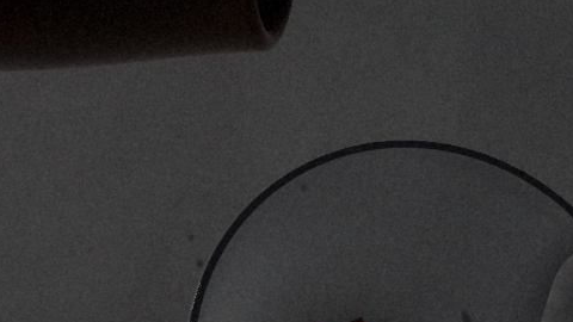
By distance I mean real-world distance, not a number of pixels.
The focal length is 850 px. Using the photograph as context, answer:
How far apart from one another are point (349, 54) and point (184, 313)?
0.419 feet

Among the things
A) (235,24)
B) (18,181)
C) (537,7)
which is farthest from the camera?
(537,7)

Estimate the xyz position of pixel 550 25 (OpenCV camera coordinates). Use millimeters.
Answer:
(113, -58, 370)

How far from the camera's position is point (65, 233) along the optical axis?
31.9 centimetres

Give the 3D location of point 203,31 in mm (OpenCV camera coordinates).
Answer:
(-10, -16, 104)

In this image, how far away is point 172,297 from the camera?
0.312m

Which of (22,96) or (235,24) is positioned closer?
(235,24)

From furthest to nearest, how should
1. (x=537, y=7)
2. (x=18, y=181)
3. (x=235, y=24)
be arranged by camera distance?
(x=537, y=7), (x=18, y=181), (x=235, y=24)

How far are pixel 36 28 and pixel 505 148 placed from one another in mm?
271

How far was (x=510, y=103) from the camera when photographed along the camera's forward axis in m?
0.353

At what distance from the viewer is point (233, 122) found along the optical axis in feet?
1.121

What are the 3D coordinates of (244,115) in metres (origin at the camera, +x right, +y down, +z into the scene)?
(-0.017, -0.018, 0.343)

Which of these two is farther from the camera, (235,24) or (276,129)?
(276,129)

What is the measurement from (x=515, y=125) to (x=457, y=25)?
0.051 meters

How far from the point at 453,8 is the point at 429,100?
0.153 ft

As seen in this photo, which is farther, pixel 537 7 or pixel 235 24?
pixel 537 7

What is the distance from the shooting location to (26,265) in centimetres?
31.3

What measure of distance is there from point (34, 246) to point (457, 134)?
171 mm

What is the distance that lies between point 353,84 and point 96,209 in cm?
11.5

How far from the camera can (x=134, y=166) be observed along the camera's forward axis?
13.05 inches

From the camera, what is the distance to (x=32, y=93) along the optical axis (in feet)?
1.120

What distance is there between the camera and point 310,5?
36.6 centimetres

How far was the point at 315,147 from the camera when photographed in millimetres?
340
